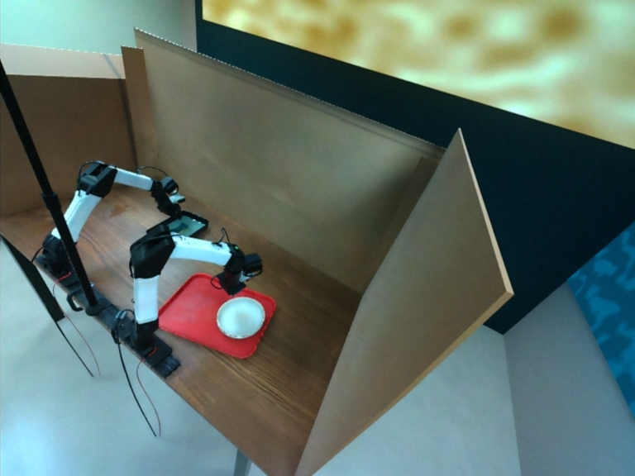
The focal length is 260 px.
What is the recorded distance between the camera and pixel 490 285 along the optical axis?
8.25 inches

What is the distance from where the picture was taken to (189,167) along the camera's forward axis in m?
1.57

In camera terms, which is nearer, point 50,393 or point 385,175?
point 385,175

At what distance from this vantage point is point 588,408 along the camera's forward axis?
133.5 cm

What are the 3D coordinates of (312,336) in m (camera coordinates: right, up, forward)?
(-0.019, -0.414, 1.080)

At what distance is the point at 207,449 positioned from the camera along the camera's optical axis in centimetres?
128.5

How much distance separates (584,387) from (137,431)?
7.748ft

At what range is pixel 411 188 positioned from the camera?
0.98m

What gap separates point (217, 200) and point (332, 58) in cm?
145.3

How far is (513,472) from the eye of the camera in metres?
1.51

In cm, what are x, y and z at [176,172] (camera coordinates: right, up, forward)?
(-90.9, 42.4, 166.1)

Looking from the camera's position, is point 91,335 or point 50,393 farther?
point 91,335

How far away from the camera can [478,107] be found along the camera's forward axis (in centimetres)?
173.2

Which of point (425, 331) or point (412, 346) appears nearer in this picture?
point (425, 331)

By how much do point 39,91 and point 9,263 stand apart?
1.45 m

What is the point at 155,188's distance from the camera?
4.010 feet

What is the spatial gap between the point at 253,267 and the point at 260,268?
1.08 inches
